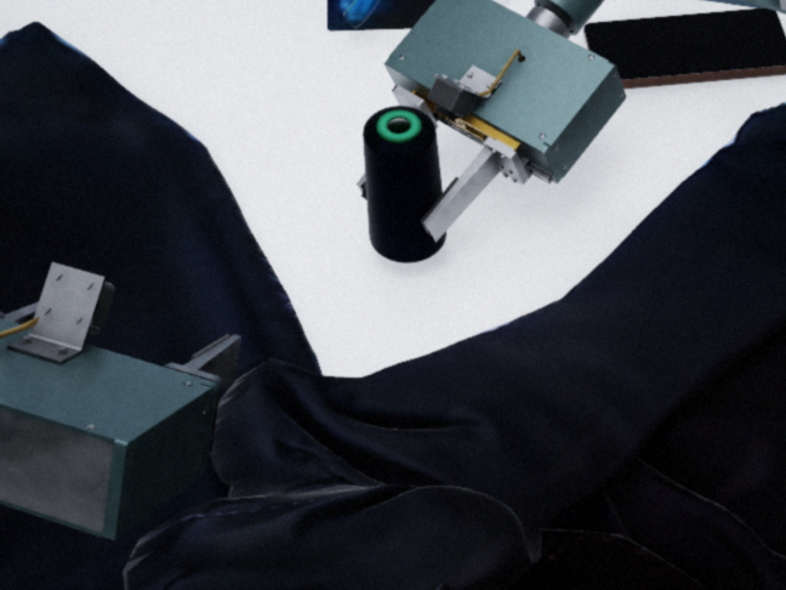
The true width of the black thread cone is 5 cm.
Of the black thread cone and the black smartphone, the one nearer the lens is the black thread cone.
